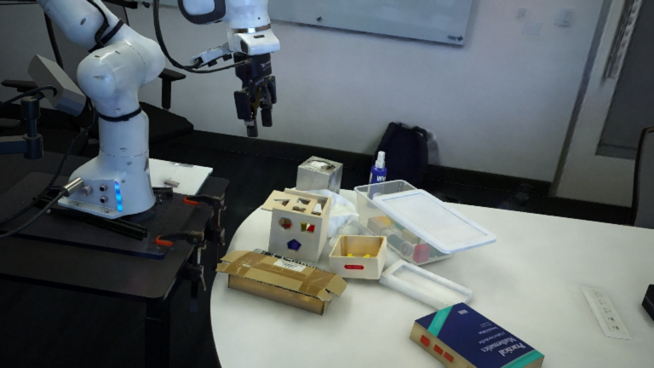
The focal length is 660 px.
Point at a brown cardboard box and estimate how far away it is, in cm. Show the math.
Location: (255, 281)
Edges: (224, 263), (334, 296)
Apparent span = sqrt((334 - 224)**2 + (296 - 263)**2) = 115 px
Physical span ~ 28.5 cm
Depth = focal length * physical span / apparent span = 660 * 28.5 / 115 = 163.6 cm
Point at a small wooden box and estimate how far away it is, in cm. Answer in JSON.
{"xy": [347, 246], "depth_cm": 186.6}
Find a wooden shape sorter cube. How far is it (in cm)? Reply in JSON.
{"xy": [311, 253], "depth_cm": 181.1}
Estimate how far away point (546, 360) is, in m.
1.551
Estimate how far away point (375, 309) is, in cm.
165.5
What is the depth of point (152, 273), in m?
1.425
